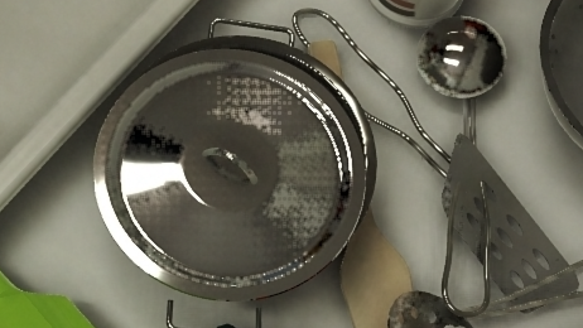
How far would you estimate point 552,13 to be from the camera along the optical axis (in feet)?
1.57

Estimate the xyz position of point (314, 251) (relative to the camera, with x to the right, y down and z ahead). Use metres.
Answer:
(0.008, 0.031, 0.431)

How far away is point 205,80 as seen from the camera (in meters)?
0.45

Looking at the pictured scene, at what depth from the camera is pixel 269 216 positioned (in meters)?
0.43

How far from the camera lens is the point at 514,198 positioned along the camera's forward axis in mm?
488

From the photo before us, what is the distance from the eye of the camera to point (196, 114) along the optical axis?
44.6cm

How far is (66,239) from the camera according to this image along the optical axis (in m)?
0.46

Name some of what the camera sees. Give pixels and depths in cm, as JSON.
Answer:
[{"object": "silver pot", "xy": [333, 80], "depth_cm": 46.1}, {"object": "silver ladle", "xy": [470, 53], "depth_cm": 49.3}]

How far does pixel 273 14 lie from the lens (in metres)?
0.51

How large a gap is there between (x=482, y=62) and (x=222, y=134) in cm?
11.7

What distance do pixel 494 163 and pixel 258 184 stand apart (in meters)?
0.11

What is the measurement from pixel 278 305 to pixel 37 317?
0.307 feet

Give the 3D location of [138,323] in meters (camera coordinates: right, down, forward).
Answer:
(-0.058, 0.061, 0.456)

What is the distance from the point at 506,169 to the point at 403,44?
0.221ft

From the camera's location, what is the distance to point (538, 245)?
484 millimetres
